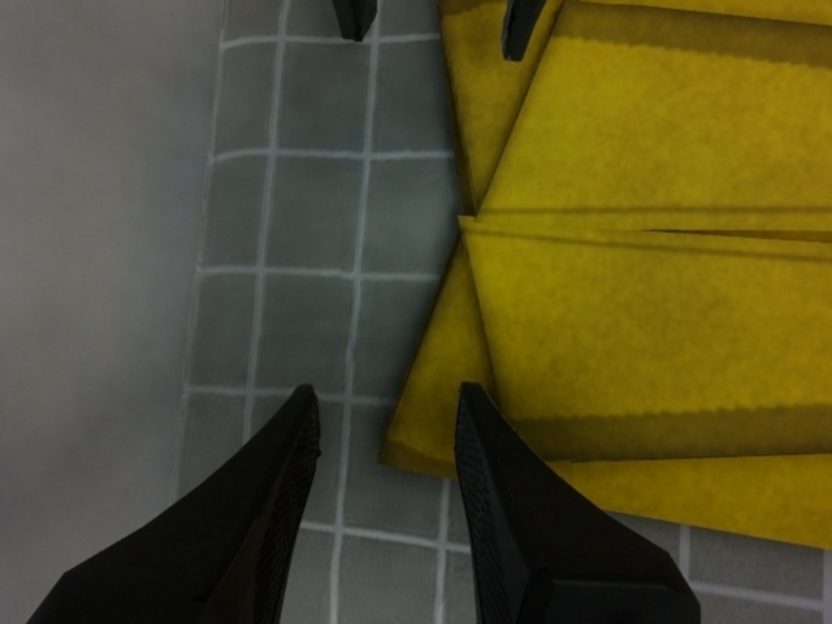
my fingertips and the spot at pixel (484,333), less than 71 mm apart? True or false?
Answer:
True.
I'm teleoperating. How do I nudge the gripper in its own frame to get to the spot at pixel (159,297)? Report lengths in mm.
Answer:
left 88, up 20 and forward 37
Relative to the hand, does the spot at pixel (797,267) fall on the left or right?
Answer:
right
